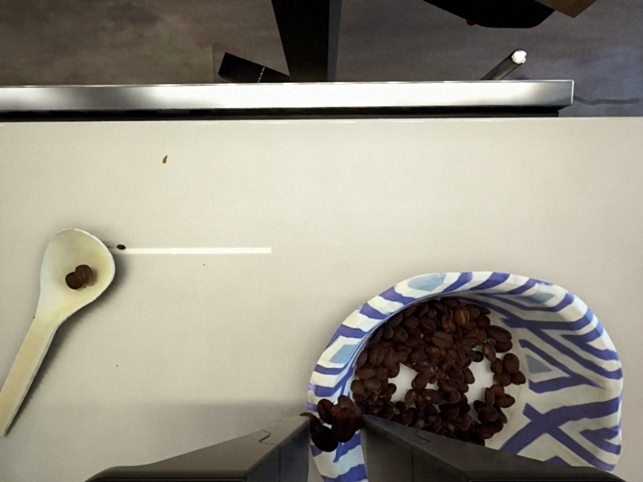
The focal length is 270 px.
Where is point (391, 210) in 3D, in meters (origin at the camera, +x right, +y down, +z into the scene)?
(0.040, -0.017, 0.154)

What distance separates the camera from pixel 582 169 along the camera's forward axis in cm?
15.1

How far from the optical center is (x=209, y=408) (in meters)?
0.166

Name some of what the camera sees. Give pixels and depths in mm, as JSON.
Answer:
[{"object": "cream spoon", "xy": [59, 306], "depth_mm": 151}]

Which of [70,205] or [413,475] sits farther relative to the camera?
[70,205]

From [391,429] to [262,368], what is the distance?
104 mm

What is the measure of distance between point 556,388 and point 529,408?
0.071 feet

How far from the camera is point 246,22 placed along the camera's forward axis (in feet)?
3.097

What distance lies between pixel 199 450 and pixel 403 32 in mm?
1216

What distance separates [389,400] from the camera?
0.156 meters

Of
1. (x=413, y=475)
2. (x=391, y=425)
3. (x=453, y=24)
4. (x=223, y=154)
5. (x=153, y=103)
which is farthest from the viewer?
(x=453, y=24)

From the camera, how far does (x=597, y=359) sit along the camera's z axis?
0.411 ft

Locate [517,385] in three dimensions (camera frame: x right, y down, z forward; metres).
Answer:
(0.113, 0.083, 0.157)

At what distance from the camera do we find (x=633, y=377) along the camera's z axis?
16.3cm

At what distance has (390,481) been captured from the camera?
72 millimetres

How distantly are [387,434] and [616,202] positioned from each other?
183 mm

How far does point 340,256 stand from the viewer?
0.513 feet

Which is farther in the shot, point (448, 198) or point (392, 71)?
point (392, 71)
